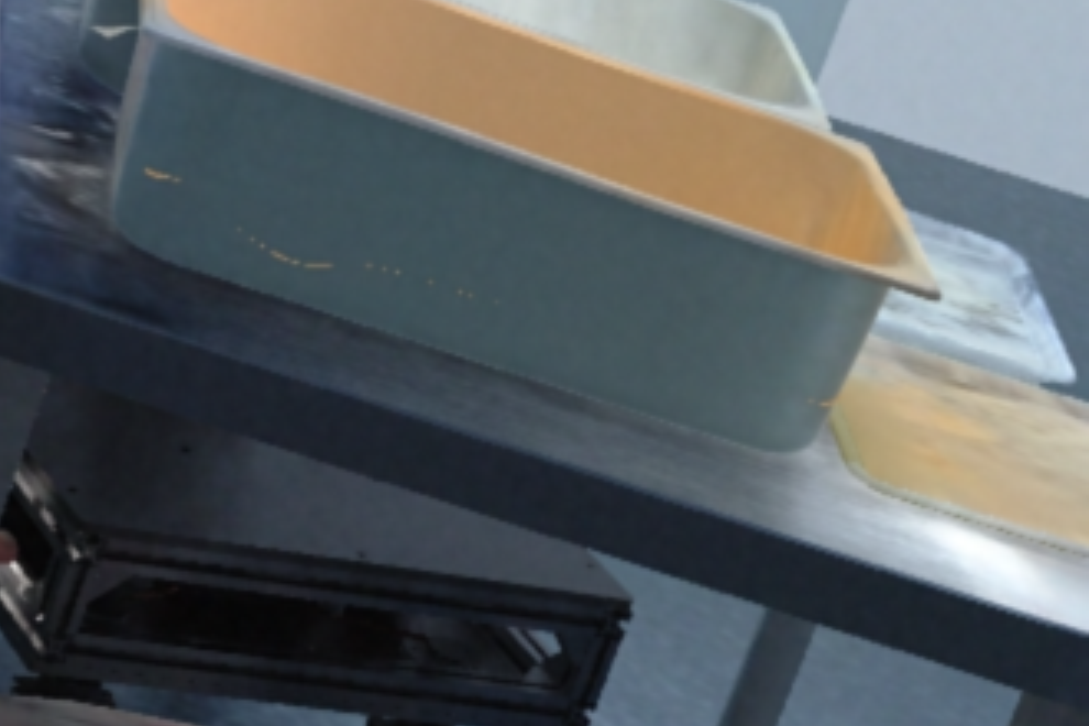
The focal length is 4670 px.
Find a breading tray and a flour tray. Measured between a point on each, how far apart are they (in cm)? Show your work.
Breading tray: pixel (308, 67), depth ~ 320.0 cm
Flour tray: pixel (734, 61), depth ~ 350.2 cm
Offset across the image ~ 33.7 cm
Depth offset = 350.2 - 320.0 = 30.2 cm
Distance = sqrt(offset across the image**2 + depth offset**2) = sqrt(33.7**2 + 30.2**2) = 45.3 cm
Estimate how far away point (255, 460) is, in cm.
395.9
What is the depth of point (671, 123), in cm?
320.3
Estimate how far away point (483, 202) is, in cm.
291.8
